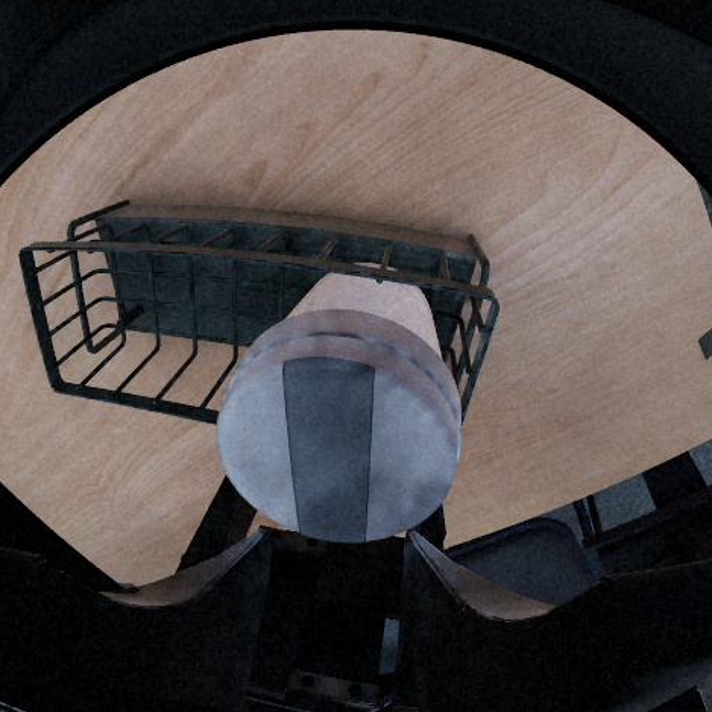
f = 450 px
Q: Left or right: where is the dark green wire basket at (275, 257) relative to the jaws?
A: left
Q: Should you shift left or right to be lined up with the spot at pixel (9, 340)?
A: left
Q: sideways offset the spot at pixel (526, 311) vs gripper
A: 11.3 cm to the right
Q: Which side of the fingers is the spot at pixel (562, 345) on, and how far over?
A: 14.3 cm to the right
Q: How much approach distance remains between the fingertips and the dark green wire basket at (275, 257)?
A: ~8.2 cm
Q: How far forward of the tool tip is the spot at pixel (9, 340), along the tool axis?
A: ~21.6 cm
